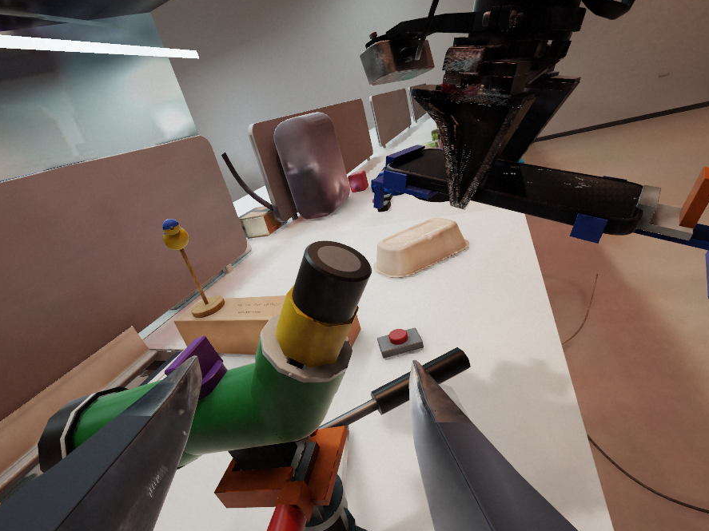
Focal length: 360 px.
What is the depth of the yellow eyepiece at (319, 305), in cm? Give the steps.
Physical span ~ 3.0 cm
Edge pixels: (287, 292), (354, 319)
Apparent span = sqrt((354 - 287)**2 + (319 - 292)**2) = 72 px
Distance = focal length * physical span / apparent span = 360 * 3.0 / 72 = 15.0 cm
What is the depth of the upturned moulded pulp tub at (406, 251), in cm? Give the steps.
Physical span ~ 17.7 cm
Edge pixels: (373, 267), (459, 229)
Apparent span = sqrt((459 - 373)**2 + (267 - 229)**2) = 94 px
Distance = focal length * physical span / apparent span = 360 * 17.7 / 94 = 67.8 cm
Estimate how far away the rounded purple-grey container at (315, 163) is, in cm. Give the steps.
Physical span ~ 32.0 cm
Edge pixels: (299, 115), (326, 216)
Apparent span = sqrt((326 - 299)**2 + (216 - 115)**2) = 105 px
Distance = focal length * physical span / apparent span = 360 * 32.0 / 105 = 109.7 cm
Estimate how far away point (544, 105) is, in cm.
26.3
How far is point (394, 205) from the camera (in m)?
1.080
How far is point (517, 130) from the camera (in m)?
0.279
